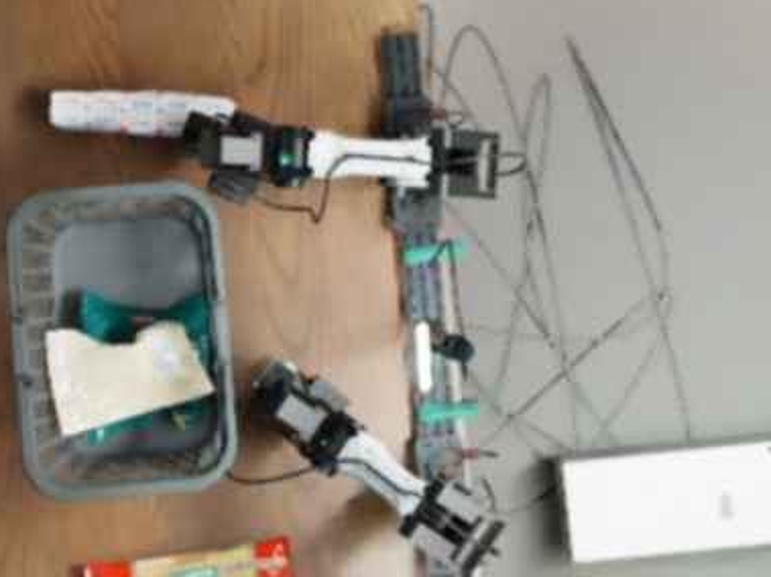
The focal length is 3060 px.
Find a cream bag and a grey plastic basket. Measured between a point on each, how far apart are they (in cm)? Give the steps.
Cream bag: pixel (163, 380), depth ≈ 440.8 cm
Grey plastic basket: pixel (161, 273), depth ≈ 452.5 cm
Difference across the image ≈ 15.2 cm
Depth difference = 452.5 - 440.8 = 11.7 cm
Distance = √(difference across the image² + depth difference²) = √(15.2² + 11.7²) = 19.2 cm
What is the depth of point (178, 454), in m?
4.499
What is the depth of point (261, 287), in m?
4.545
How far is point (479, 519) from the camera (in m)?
4.087
